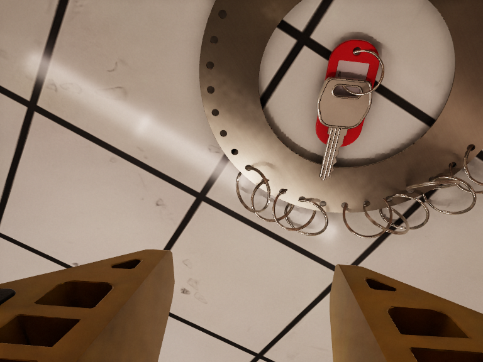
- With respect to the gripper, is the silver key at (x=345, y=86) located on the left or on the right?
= right
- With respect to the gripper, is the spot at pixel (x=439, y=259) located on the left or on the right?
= right
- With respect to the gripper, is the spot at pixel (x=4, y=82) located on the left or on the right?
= left
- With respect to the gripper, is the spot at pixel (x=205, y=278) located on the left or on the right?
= left
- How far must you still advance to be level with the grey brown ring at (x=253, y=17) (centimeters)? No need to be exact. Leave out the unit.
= 11
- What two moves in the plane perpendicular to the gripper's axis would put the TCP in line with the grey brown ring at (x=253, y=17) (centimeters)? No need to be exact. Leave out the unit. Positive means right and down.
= [-1, -4]
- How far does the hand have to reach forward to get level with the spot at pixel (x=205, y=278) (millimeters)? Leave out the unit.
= 111
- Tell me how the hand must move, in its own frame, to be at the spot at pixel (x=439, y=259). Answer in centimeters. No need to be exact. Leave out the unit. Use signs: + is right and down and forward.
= [10, 9, 11]
